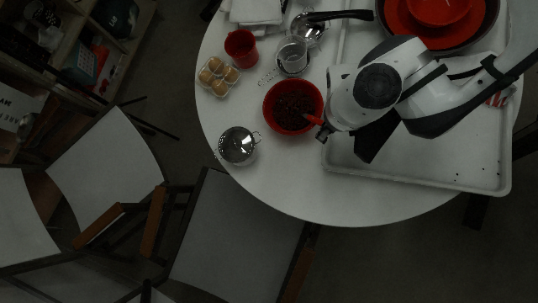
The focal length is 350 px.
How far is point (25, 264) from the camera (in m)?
1.15
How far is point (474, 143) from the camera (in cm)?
87.2
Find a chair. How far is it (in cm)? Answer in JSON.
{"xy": [93, 165], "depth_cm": 145.1}
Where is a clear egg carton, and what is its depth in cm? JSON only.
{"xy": [210, 73], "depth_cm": 98.2}
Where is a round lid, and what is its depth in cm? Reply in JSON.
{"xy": [230, 143], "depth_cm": 91.8}
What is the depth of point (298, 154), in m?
0.95
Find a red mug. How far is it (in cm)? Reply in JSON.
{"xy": [234, 45], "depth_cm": 103.9}
